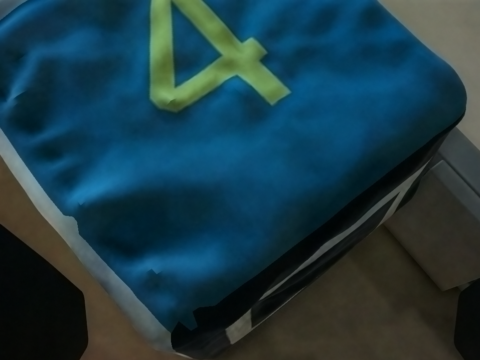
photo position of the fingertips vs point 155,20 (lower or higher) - Lower
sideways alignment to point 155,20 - Left 2.3cm
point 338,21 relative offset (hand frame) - Right 1.4cm, up 5.7cm, forward 1.6cm
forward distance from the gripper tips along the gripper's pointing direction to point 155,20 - 1.6cm
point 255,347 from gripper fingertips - 6.4cm
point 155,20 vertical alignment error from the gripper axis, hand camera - Up 5.7cm
